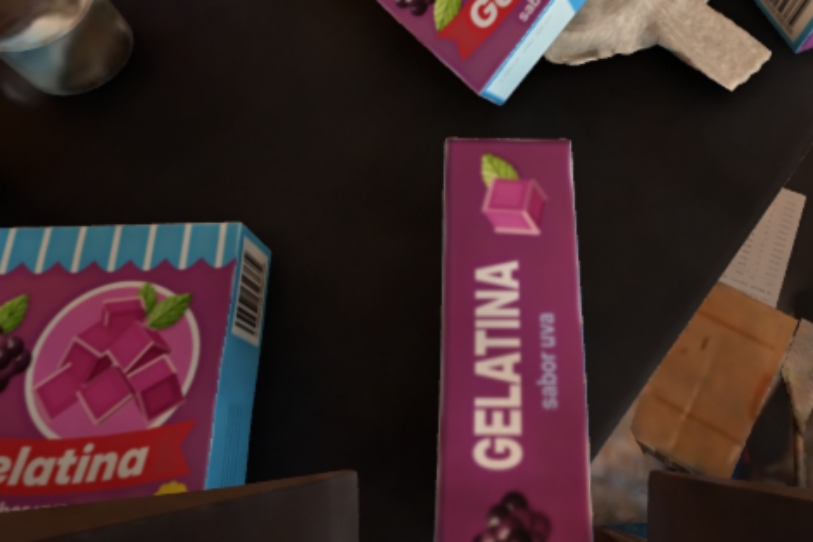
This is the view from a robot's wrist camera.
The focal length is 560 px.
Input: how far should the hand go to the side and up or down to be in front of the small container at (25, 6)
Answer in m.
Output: left by 0.176 m, then up by 0.129 m
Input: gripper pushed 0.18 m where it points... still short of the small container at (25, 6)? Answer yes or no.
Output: no
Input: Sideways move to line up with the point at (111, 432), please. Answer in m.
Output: left by 0.108 m
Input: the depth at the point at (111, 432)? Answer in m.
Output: 0.156 m
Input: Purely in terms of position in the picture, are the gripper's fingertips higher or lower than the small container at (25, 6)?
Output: lower
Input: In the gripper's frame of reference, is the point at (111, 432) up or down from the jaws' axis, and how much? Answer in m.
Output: down by 0.010 m
